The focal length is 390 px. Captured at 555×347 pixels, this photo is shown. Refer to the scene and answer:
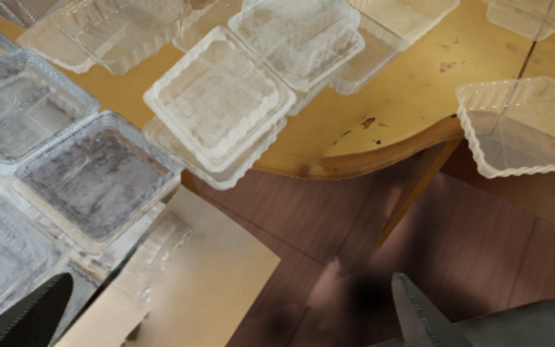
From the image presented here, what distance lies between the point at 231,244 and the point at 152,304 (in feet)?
0.310

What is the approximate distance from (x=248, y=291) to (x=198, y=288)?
0.055 m

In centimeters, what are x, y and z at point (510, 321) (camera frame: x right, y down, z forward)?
(46.1, 29.3, 76.4)

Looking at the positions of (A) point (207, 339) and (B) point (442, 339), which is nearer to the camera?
(B) point (442, 339)

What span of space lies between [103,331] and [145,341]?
0.127 feet

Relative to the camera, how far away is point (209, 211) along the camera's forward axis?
404mm

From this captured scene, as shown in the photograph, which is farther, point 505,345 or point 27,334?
point 505,345

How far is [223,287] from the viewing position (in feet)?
1.303

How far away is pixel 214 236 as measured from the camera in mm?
400

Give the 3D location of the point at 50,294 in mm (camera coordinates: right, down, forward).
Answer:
(-56, 30, 95)

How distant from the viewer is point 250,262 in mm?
414

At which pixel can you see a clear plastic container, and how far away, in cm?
[502,113], 40.4 cm

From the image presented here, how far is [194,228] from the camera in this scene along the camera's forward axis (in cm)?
39.6

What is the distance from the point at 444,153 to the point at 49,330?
0.642 m

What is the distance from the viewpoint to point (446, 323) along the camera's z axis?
8.3cm

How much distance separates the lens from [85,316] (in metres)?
0.354

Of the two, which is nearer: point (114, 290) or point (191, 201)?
point (114, 290)

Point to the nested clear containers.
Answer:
(210, 99)

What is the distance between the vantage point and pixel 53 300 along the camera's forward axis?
9.6 cm
